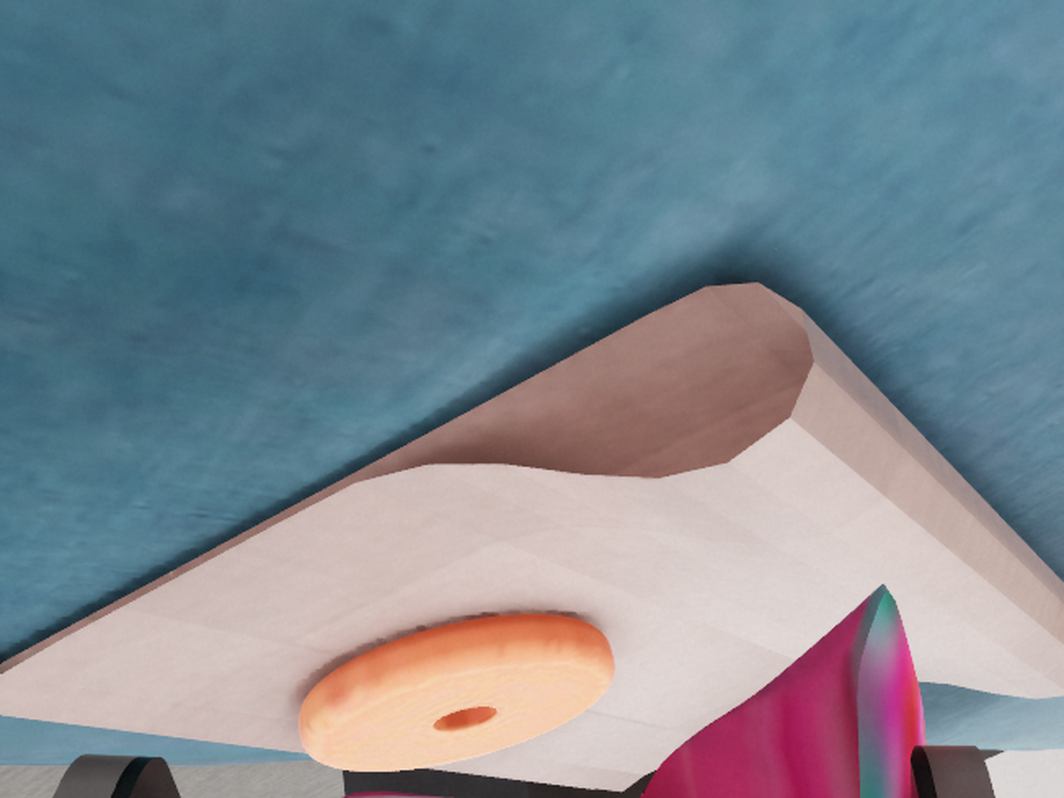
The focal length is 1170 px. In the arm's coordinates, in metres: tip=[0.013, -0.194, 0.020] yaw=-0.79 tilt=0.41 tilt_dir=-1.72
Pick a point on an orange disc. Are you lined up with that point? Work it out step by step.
Orange disc: at (387, 712)
Where the gripper would land: (405, 141)
Error right in the picture ≈ -0.035 m
Error up in the picture ≈ -0.188 m
Picture right, in the arm's axes = (cos(yaw), sin(yaw)) = (cos(-0.79), sin(-0.79)) = (0.704, -0.710)
Picture up, in the arm's axes = (-sin(yaw), cos(yaw)) = (0.710, 0.704)
Move = error right × picture right + error up × picture up = -0.035 × (0.704, -0.710) + (-0.188) × (0.710, 0.704) = (-0.158, -0.108) m
New position = tip + move = (0.013, -0.194) + (-0.158, -0.108) = (-0.145, -0.302) m
Length of the move = √((-0.158)² + (-0.108)²) = 0.191 m
Lined up (within 0.02 m)? 0.191 ≥ 0.02, so no
